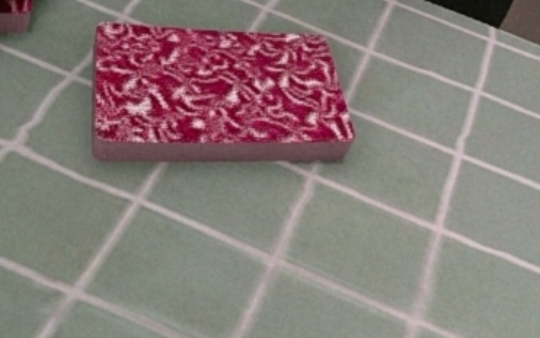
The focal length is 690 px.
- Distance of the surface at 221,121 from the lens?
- 0.237 m
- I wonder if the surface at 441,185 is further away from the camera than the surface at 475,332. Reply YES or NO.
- YES
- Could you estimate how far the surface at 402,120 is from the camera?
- 0.266 m
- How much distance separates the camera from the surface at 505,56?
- 0.304 m
